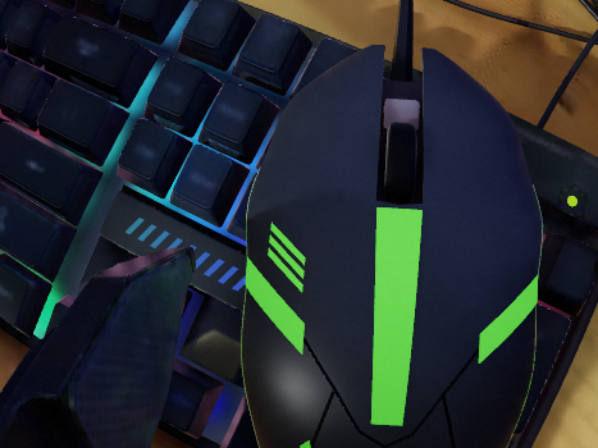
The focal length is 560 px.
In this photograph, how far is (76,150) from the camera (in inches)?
6.29

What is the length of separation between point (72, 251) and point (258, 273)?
8.1 centimetres

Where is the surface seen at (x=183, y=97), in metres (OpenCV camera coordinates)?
(-0.032, -0.034, 0.150)

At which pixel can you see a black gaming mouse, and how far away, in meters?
[343, 275], 0.104 meters

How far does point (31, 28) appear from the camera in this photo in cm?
16.0

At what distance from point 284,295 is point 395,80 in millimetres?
60

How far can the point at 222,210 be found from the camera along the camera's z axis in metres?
0.152

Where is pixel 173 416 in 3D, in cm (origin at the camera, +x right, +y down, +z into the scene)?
(-3.5, 5.2, 14.5)

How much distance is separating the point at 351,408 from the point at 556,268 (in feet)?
0.230

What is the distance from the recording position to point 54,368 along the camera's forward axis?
2.53 inches

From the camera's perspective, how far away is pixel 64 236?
0.159 metres

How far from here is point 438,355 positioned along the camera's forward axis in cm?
9.8

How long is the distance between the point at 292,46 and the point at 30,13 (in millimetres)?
90

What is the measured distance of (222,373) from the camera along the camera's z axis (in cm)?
15.6

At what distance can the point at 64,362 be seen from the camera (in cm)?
6.5

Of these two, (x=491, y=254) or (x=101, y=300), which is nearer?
(x=101, y=300)

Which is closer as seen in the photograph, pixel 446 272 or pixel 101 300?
pixel 101 300

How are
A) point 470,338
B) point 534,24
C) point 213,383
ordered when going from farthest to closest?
point 534,24 > point 213,383 > point 470,338
